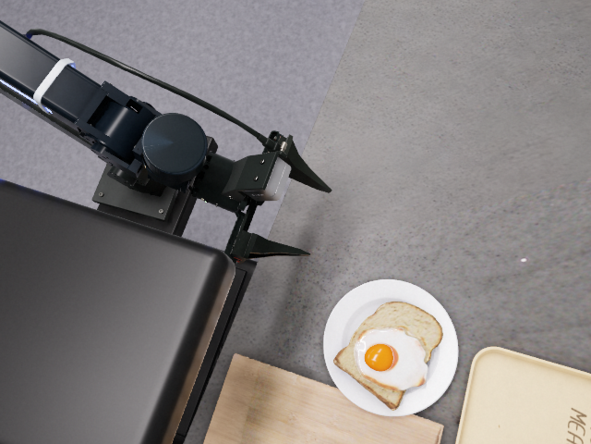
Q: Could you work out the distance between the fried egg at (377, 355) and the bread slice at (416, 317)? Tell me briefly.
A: Looks like 8.9 centimeters.
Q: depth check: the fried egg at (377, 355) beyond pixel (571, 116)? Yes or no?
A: no
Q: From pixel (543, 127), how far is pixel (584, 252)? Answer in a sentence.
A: I get 22.5 centimeters.
